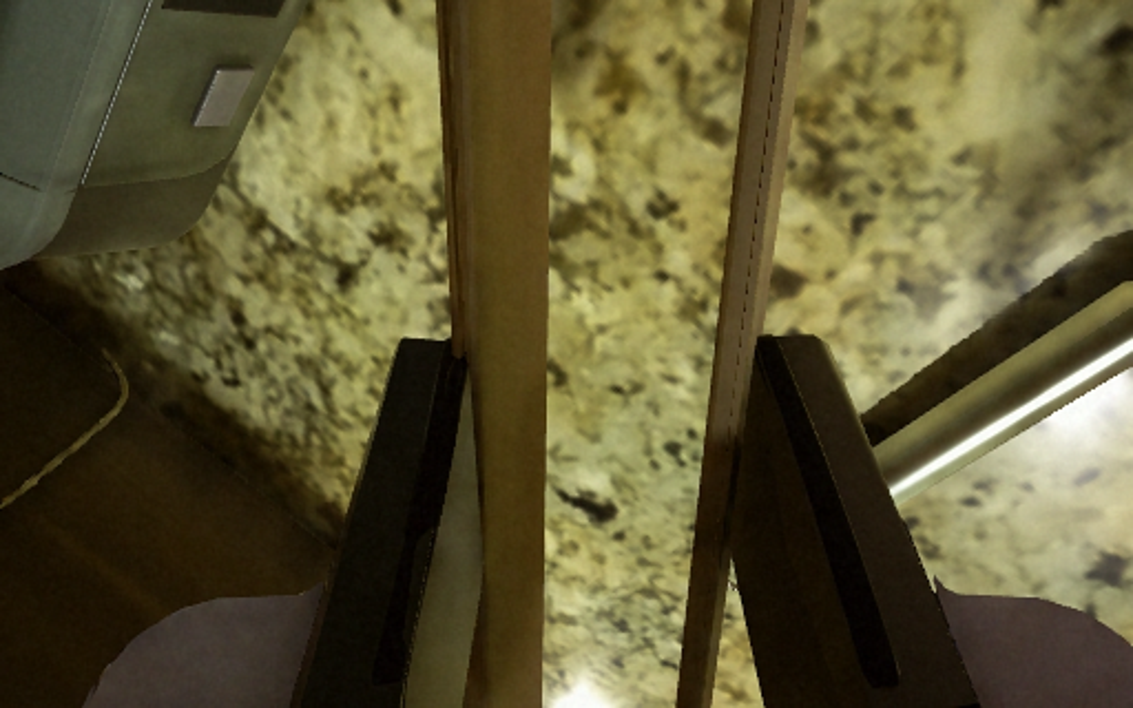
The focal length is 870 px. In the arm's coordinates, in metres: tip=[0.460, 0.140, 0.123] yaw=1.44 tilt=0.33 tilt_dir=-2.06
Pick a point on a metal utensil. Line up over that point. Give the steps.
Metal utensil: at (1061, 355)
Spot straight below the gripper: (783, 71)
Gap right in the picture ≈ 0.075 m
Gap up in the picture ≈ -0.060 m
Picture right, in the arm's axes = (cos(yaw), sin(yaw)) = (cos(1.44), sin(1.44)) = (0.130, 0.991)
Picture up, in the arm's axes = (-sin(yaw), cos(yaw)) = (-0.991, 0.130)
Move = gap right · picture right + gap up · picture up = 0.075 · (0.130, 0.991) + (-0.060) · (-0.991, 0.130) = (0.069, 0.067) m
Target = tip + move = (0.460, 0.140) + (0.069, 0.067) = (0.529, 0.207) m
Distance to move = √(0.069² + 0.067²) = 0.096 m
Lined up before the move (within 0.02 m)? 0.096 ≥ 0.02, so no
